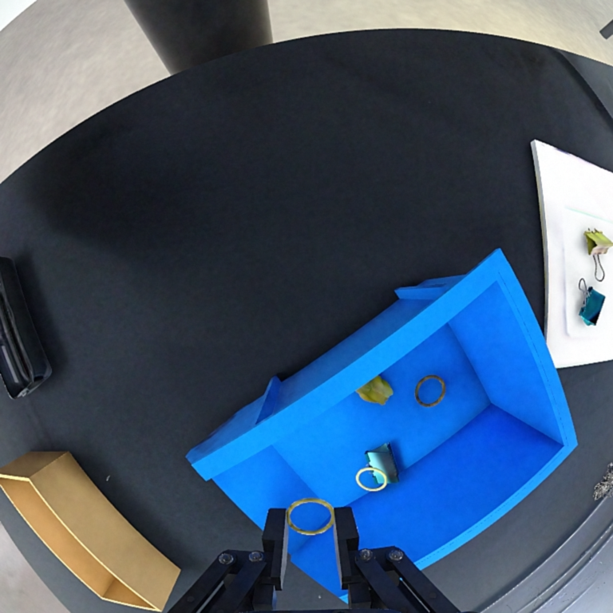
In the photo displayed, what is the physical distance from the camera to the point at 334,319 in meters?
0.176

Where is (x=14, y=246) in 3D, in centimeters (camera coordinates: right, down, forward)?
(-25.0, -5.2, 17.5)

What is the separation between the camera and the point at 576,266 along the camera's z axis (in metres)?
0.169

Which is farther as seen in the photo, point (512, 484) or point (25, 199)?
point (25, 199)

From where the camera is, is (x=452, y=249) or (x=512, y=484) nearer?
(x=512, y=484)

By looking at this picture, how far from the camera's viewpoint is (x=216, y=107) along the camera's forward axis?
17.2cm

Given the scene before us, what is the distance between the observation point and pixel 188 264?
0.575 ft

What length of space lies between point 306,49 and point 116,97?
1251 mm

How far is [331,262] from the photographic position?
6.90 inches

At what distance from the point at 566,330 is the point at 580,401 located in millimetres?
75

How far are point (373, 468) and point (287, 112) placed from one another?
0.233 metres

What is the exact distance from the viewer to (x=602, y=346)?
0.563 feet

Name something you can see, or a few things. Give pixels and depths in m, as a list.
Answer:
- teal binder clip (590, 314): 0.163 m
- yellow rubber band (322, 530): 0.104 m
- small cardboard box (81, 531): 0.136 m
- blue parts bin (490, 320): 0.120 m
- yellow binder clip (603, 245): 0.154 m

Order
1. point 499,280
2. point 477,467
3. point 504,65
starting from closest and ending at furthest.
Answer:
point 499,280, point 477,467, point 504,65

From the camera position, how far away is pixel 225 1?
0.509ft

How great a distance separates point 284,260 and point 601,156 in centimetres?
32.0

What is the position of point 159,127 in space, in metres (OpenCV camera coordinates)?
(-0.103, -0.125, 0.172)

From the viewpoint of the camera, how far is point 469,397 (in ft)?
0.572
